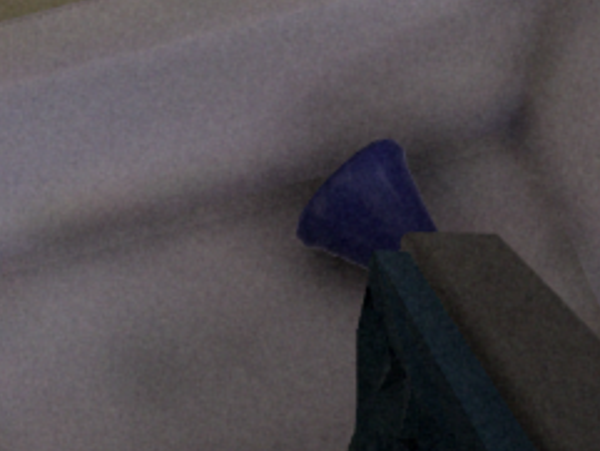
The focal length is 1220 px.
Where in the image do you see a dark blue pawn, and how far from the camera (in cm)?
(364,203), 14.8 cm

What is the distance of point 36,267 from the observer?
16.1 cm

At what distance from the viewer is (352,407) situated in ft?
0.49

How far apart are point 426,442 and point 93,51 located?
0.326ft

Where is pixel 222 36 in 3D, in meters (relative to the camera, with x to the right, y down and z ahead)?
(-0.009, -0.022, 0.147)

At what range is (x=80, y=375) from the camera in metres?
0.15

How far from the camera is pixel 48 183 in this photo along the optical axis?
155mm

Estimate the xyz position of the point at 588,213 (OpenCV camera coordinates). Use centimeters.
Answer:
(3.5, -0.1, 15.6)

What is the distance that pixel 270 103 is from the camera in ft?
0.51

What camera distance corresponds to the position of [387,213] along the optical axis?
149mm

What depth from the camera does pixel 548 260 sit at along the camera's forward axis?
0.16m

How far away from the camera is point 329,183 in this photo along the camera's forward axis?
0.15 metres
